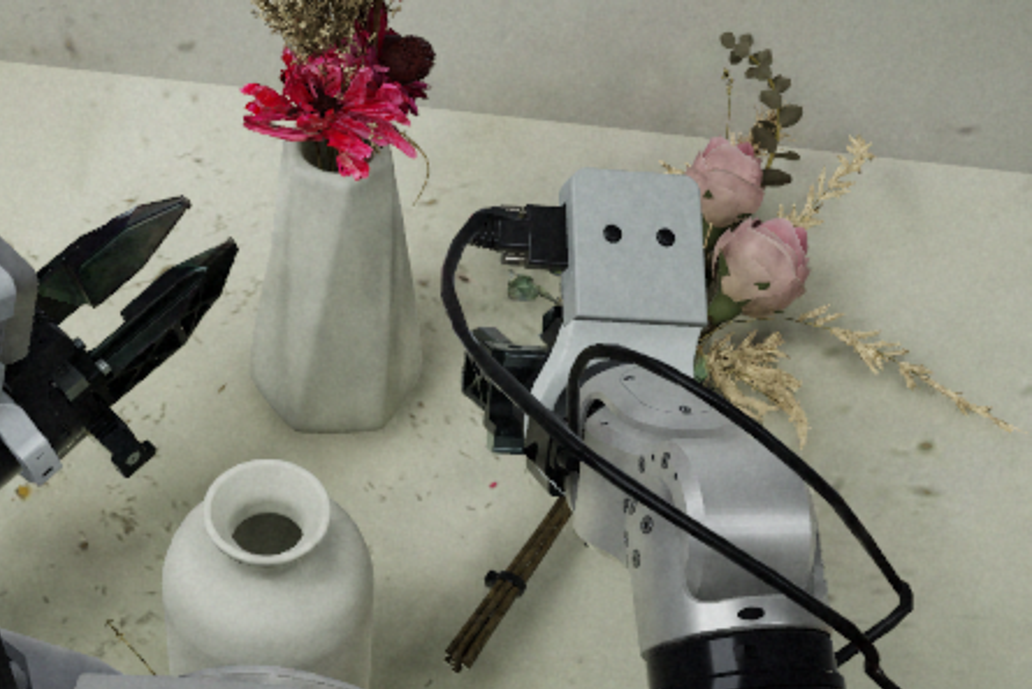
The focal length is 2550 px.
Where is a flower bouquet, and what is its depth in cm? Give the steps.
Position in the image: (351, 100)
Edge pixels: (238, 90), (428, 90)
Apparent size = 428 - 238 = 190 px
Physical size ≈ 7.4 cm
Depth = focal length · physical size / apparent size = 2550 · 7.4 / 190 = 99.3 cm
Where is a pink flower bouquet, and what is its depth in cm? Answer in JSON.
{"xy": [727, 172], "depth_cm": 109.9}
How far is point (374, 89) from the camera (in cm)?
95.0
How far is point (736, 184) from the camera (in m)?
1.100
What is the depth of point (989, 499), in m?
1.080
